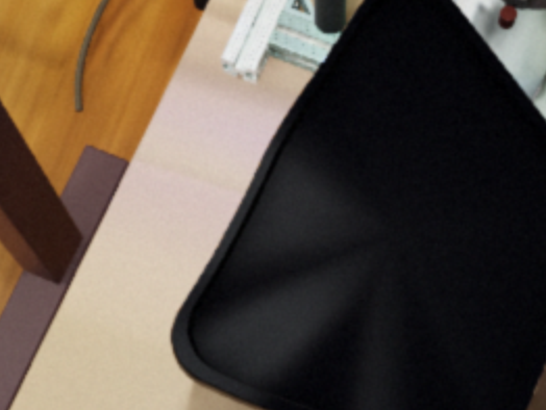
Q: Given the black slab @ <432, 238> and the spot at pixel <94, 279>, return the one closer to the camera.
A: The black slab @ <432, 238> sits closer.
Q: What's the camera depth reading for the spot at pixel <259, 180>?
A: The camera is 117.3cm from the spot at pixel <259, 180>.
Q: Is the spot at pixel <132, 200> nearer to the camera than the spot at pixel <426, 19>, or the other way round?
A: The spot at pixel <426, 19> is closer.
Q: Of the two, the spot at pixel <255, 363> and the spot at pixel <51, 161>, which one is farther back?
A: The spot at pixel <51, 161> lies farther out.
